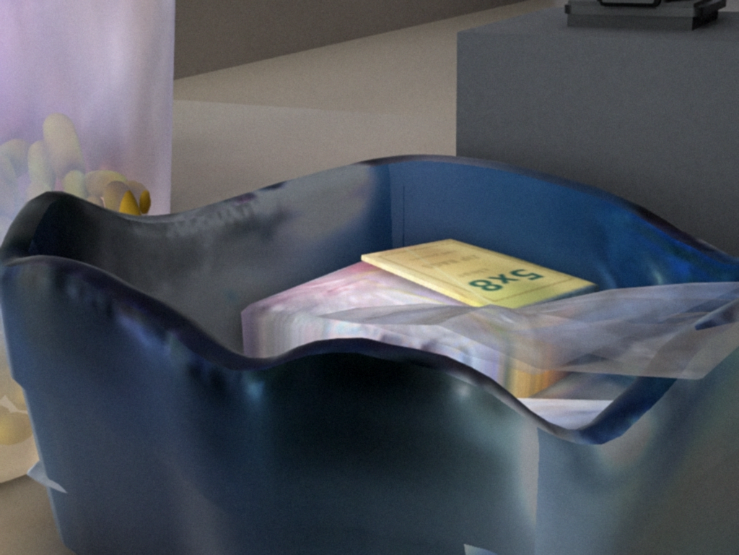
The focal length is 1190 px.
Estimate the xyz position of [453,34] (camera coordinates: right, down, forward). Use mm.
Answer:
(138, -399, 1965)

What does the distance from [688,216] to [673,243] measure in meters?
0.104

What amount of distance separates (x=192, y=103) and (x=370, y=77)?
270 mm

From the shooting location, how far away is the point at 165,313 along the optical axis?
301 millimetres

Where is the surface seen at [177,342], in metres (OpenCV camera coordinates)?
(-0.047, 0.016, 0.291)

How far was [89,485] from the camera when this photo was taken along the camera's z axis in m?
0.354

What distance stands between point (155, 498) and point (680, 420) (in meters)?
0.141

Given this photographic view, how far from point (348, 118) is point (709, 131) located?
0.727 meters

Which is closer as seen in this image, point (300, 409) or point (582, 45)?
point (300, 409)

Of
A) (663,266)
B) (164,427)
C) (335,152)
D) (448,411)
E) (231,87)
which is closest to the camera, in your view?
(448,411)

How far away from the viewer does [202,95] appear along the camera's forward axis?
1.379 m

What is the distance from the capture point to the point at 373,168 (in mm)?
508

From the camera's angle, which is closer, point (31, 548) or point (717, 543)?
point (717, 543)

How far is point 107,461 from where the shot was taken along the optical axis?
340 mm

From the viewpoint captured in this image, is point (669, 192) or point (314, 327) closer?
point (314, 327)

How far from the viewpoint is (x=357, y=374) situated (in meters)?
0.258

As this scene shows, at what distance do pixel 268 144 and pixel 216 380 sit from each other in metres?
0.829

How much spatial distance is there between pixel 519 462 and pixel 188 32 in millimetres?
1330

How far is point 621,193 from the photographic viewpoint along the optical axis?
1.766ft

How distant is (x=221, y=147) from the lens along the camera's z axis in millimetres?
1079

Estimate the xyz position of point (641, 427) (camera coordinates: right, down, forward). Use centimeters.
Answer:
(6.2, 3.4, 27.2)

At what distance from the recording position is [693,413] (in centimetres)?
29.2

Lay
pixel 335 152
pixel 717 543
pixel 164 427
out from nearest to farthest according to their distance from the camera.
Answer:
pixel 164 427 < pixel 717 543 < pixel 335 152
